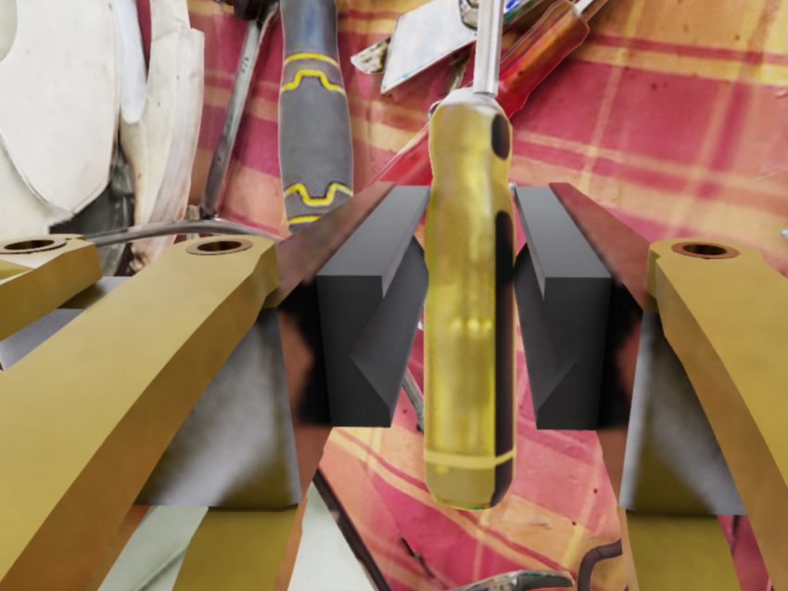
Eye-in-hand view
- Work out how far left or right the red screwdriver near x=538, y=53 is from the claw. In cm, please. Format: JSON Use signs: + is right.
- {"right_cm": 2.3}
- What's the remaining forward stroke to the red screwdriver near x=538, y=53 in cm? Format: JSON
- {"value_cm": 11.0}
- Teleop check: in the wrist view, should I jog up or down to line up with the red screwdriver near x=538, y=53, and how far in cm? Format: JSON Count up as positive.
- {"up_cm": 4.2}
